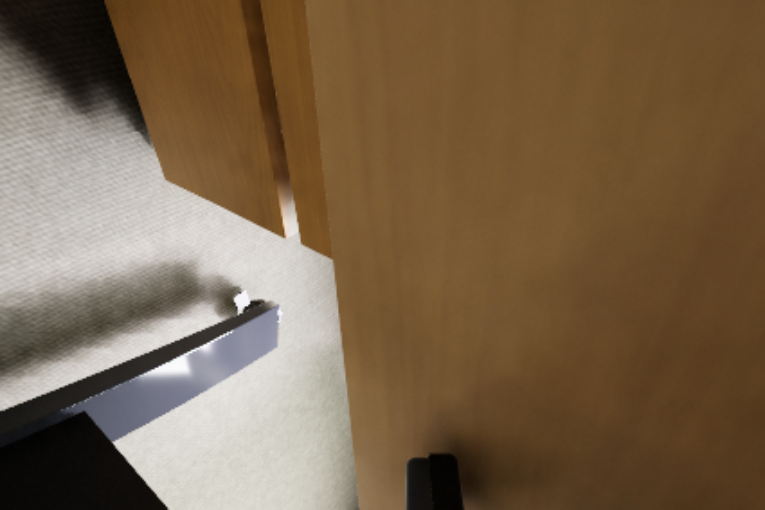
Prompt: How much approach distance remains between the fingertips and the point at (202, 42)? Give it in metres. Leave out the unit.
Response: 0.32

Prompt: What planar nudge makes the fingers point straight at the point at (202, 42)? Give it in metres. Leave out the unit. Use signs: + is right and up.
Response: -0.15, +0.10

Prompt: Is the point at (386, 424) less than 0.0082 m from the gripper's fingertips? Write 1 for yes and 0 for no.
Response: 0

